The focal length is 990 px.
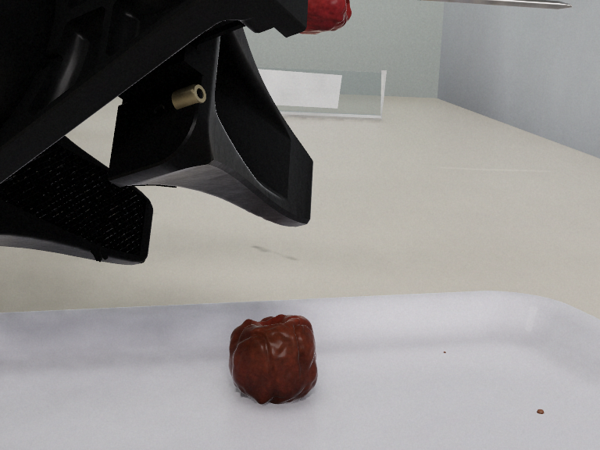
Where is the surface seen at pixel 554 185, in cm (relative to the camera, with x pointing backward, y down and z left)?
(-82.2, -3.3, -21.2)

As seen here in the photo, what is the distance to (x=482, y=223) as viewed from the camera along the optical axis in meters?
0.636

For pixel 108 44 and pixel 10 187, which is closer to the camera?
pixel 108 44

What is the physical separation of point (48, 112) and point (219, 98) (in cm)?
5.6

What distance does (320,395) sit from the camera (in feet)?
1.018

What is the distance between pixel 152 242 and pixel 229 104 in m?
0.294

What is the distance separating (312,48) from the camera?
1955mm

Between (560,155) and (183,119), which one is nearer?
(183,119)

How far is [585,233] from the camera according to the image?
615 millimetres

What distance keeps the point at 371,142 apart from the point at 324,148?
9.2 centimetres

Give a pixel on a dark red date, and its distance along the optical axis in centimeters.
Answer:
[285,368], 29.6 centimeters

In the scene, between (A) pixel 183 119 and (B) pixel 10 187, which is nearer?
(A) pixel 183 119

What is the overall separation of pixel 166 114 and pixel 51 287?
240 millimetres

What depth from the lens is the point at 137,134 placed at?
21.5cm

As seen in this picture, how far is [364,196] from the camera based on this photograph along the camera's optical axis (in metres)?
0.720

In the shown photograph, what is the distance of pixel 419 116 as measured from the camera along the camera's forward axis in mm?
1503

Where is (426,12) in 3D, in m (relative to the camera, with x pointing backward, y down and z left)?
(-1.958, -0.422, -0.252)

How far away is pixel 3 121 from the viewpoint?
0.680ft
